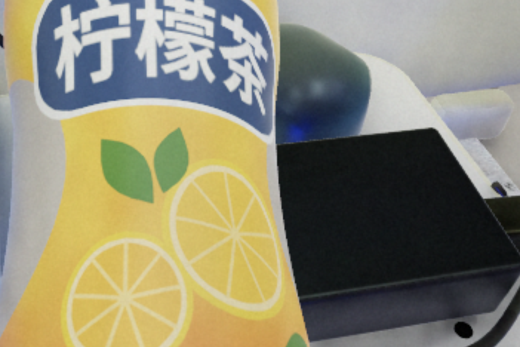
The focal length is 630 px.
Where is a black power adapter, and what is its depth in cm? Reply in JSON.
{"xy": [351, 209], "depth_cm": 23.6}
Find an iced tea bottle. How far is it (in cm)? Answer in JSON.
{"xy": [182, 235], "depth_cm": 9.8}
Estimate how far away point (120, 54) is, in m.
0.117
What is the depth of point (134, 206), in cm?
10.0
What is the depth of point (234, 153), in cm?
11.3
